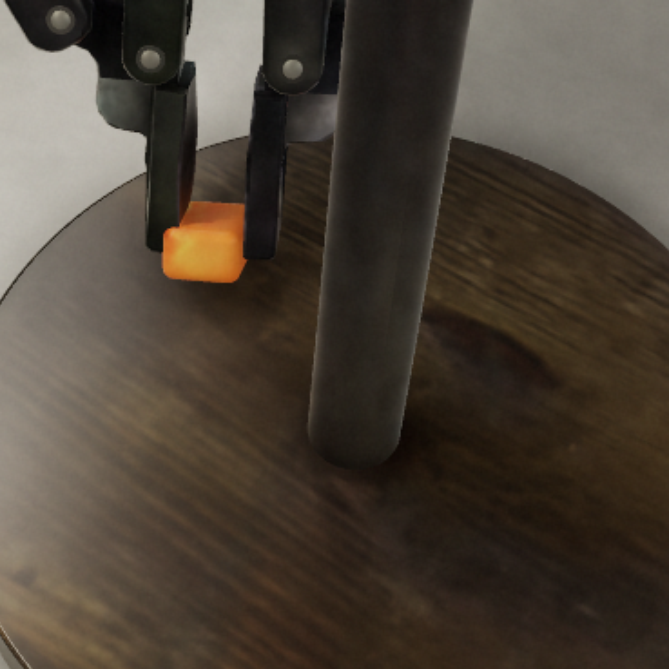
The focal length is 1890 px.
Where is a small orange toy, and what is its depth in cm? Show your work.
Pixel: (216, 247)
Edges: (163, 242), (242, 242)
Apparent size = 242 − 163 = 79 px
Physical size ≈ 1.7 cm
Distance from the camera = focal length × physical size / apparent size = 1890 × 1.7 / 79 = 40.7 cm
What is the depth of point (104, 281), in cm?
41.4
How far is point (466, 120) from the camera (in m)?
0.456
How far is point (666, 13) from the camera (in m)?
0.473
